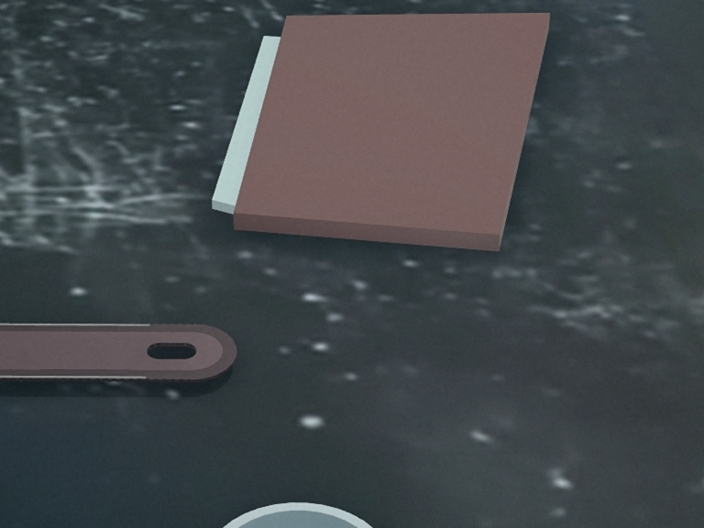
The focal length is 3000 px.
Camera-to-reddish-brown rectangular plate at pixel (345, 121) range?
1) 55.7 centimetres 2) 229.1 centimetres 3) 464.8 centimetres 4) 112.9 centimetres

1

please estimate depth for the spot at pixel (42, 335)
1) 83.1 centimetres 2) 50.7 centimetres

2

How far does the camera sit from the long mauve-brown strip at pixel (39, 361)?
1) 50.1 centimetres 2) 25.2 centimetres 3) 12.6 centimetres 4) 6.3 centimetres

1

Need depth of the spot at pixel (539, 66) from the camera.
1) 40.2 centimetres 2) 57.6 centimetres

2

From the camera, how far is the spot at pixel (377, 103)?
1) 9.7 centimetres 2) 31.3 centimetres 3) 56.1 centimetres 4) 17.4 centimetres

3

